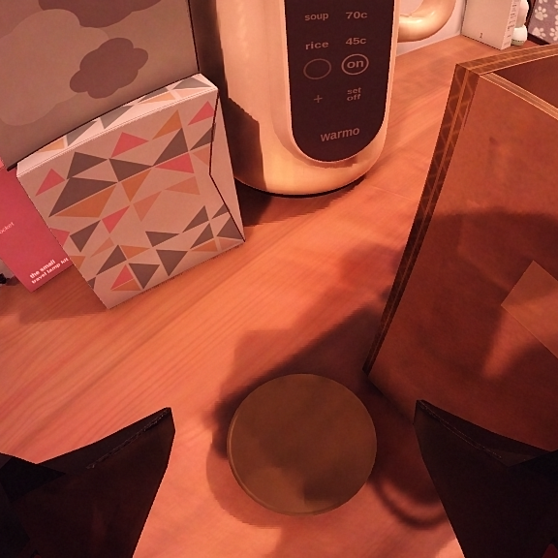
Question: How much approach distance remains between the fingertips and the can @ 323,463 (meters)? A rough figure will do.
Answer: ~0.02 m

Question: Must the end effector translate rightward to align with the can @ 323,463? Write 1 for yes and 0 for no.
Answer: 1

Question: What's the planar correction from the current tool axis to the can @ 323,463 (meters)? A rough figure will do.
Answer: right by 0.01 m, down by 0.04 m

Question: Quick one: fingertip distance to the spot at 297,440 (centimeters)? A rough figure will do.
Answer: ~4 cm

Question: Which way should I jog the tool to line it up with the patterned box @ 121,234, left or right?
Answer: left

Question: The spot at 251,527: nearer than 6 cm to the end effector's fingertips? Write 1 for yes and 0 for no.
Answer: 0

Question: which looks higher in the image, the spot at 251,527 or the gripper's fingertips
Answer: the gripper's fingertips

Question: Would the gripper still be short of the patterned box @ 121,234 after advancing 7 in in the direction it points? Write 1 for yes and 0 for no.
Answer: 0

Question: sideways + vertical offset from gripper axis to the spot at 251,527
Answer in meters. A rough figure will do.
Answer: left by 0.02 m, down by 0.08 m

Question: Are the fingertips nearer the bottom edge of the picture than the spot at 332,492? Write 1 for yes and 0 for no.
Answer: 0

